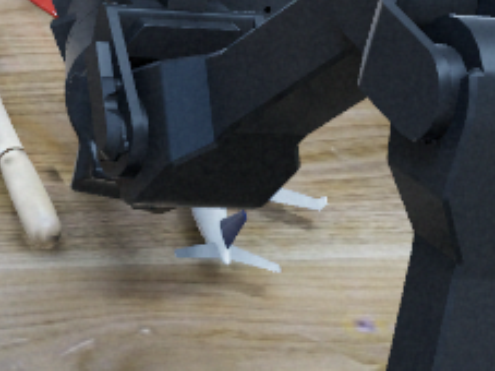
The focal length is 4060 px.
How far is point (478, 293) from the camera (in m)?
1.480
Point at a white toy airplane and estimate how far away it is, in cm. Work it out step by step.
Location: (227, 228)
Edge pixels: (227, 263), (234, 213)
Size in the image = √((234 − 227)² + (263 − 213)²) = 50 px
Real size ≈ 2.4 cm
Depth = focal length × real size ÷ size in the image = 4060 × 2.4 ÷ 50 = 194.9 cm
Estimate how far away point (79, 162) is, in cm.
174.9
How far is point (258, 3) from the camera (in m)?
1.821
